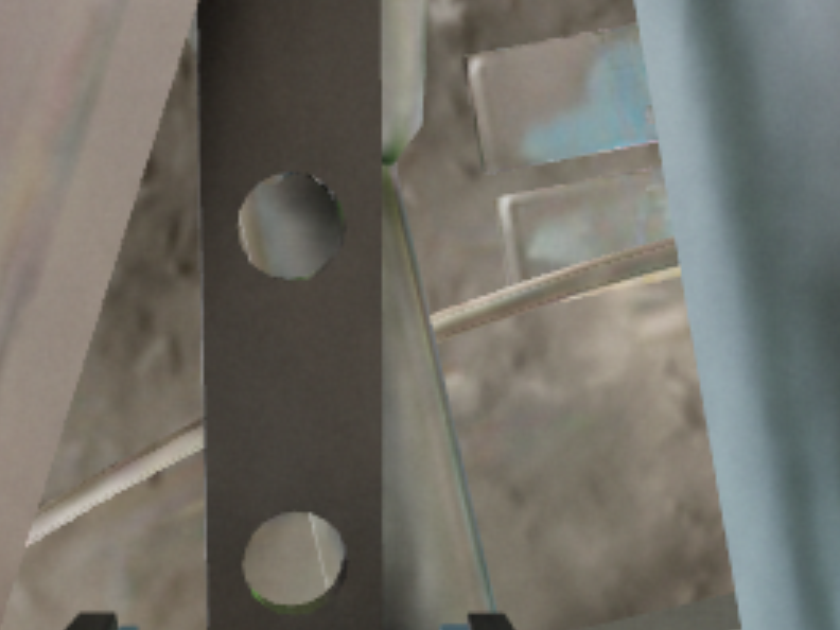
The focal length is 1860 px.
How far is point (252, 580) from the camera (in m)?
0.98
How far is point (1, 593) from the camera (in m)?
0.18
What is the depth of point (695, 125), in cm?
24.3
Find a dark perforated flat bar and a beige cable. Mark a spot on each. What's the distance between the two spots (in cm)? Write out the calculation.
Dark perforated flat bar: pixel (262, 100), depth ~ 19.3 cm
Beige cable: pixel (510, 297), depth ~ 77.6 cm
Difference across the image ~ 8.3 cm
Depth difference = 77.6 - 19.3 = 58.3 cm
Straight-line distance = sqrt(difference across the image**2 + depth difference**2) = sqrt(8.3**2 + 58.3**2) = 58.9 cm
